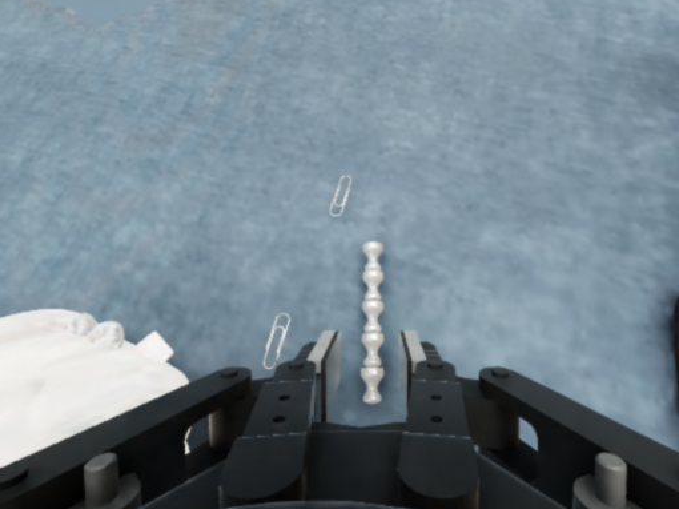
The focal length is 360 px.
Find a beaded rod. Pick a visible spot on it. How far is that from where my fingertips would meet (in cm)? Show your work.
Where the fingertips would meet: pixel (369, 359), depth ≈ 14.9 cm
Beaded rod: pixel (370, 375), depth ≈ 16.8 cm
Ahead = object depth - fingertip depth = 16.8 - 14.9 = 1.9 cm
Right of the fingertips ≈ 0.0 cm
Down from the fingertips ≈ 1.4 cm
Distance = √(ahead² + right² + down²) = √(1.9² + 0.0² + 1.4²) = 2.4 cm
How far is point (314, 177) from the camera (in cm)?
22.0
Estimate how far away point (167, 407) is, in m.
0.087
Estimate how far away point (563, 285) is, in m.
0.194
